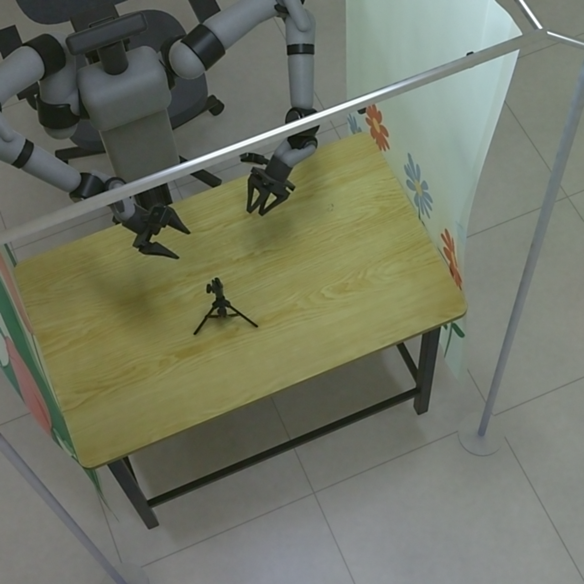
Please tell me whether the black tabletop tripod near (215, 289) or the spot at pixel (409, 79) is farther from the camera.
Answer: The black tabletop tripod near (215, 289).
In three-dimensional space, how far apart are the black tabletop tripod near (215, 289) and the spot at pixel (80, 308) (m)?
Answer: 0.40 meters.
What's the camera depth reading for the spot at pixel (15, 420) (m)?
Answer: 3.38 meters.
